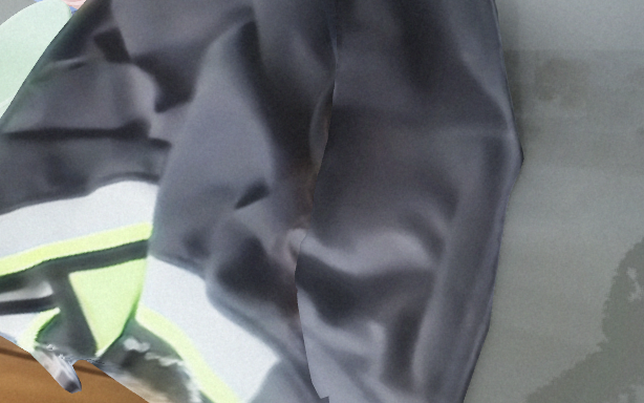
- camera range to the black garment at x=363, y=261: 25.3 cm
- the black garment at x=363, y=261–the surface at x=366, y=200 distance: 3.7 cm
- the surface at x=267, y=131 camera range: 27.7 cm
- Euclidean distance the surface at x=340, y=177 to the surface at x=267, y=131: 5.2 cm
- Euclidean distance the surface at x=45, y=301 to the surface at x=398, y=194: 27.1 cm
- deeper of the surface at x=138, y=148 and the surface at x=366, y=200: The surface at x=138, y=148
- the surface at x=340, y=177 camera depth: 27.9 cm
